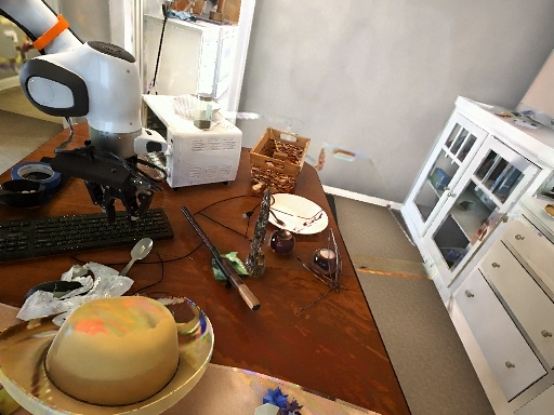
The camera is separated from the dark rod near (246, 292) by 0.654m.
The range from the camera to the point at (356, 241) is 2.375m.
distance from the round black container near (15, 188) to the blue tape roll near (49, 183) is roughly 0.073m
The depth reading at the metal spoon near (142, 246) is 0.774m.
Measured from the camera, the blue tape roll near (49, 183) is 0.863m away.
